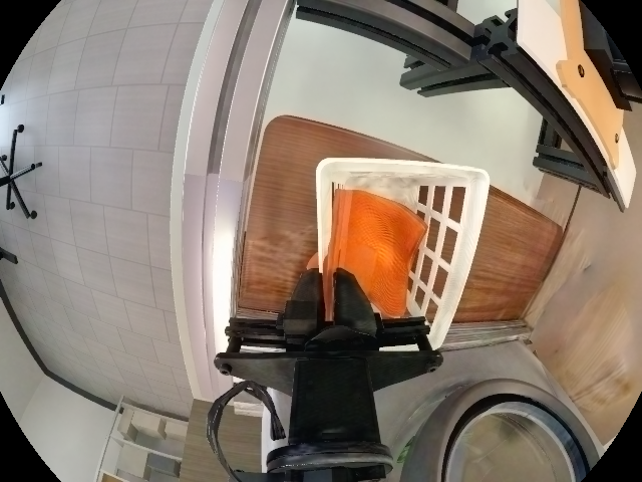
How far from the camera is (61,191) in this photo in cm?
81.3

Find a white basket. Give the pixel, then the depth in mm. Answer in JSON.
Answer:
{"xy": [399, 178], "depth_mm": 178}

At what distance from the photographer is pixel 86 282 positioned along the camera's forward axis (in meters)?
1.067

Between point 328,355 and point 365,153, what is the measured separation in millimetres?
143

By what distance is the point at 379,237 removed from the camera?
0.611 ft

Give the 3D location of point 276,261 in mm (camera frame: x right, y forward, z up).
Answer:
(-37, 201, -17)

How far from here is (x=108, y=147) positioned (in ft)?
2.636

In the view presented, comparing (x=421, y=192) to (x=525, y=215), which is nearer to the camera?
(x=421, y=192)

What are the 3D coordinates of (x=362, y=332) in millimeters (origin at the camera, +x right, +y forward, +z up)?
(17, 95, -38)

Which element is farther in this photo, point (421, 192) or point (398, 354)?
point (421, 192)

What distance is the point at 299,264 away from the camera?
0.205 metres

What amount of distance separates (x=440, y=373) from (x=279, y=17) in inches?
12.39

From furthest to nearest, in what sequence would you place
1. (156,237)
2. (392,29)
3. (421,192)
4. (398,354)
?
(156,237)
(421,192)
(392,29)
(398,354)

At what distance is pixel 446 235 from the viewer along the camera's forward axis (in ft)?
0.698

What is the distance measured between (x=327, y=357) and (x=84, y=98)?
153.0cm

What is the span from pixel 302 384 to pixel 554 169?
43.0 centimetres

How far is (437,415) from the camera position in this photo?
0.139 metres

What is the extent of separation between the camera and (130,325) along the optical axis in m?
1.244
